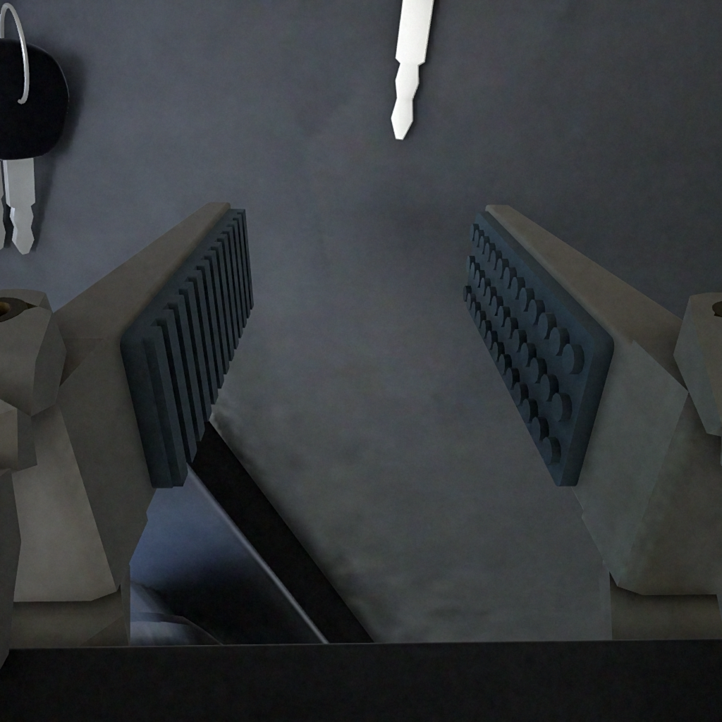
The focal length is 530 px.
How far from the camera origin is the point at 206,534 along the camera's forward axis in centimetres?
19.3

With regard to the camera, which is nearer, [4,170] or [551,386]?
[551,386]

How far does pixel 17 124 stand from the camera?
14.4cm

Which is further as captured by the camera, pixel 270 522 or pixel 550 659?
pixel 270 522

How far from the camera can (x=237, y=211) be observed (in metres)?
0.095

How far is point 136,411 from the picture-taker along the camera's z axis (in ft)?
0.177

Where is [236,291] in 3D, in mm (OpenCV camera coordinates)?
(-21, -12, 89)

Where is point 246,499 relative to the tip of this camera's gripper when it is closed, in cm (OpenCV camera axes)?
(-4.3, 7.2, 9.7)

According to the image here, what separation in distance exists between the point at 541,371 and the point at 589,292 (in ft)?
0.035

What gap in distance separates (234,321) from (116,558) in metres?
0.045

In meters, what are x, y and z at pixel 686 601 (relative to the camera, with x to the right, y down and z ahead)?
(0.031, 0.023, 0.050)

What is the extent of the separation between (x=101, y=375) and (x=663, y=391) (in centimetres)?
4.8

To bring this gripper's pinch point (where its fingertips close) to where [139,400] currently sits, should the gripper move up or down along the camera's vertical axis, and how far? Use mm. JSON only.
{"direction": "down", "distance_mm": 24}

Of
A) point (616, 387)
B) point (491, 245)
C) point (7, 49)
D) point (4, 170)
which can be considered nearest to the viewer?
point (616, 387)

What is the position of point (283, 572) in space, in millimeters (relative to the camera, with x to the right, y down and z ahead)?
(-29, 81, 202)

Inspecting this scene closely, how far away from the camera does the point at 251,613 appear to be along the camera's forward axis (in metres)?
0.209

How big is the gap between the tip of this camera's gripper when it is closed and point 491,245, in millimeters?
28

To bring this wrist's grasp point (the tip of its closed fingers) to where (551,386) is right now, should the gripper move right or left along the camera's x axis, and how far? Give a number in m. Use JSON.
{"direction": "right", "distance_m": 0.022}

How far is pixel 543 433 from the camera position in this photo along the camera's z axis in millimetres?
63

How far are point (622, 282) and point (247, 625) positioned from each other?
20.3 cm

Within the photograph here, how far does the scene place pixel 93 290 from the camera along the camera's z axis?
0.059m

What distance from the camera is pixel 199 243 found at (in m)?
0.077

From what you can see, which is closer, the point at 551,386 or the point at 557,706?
the point at 557,706

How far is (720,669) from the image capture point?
0.022 meters

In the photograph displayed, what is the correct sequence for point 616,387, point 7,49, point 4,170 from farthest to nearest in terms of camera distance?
point 4,170 → point 7,49 → point 616,387

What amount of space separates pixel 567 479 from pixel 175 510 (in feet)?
0.534

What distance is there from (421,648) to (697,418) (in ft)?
0.102
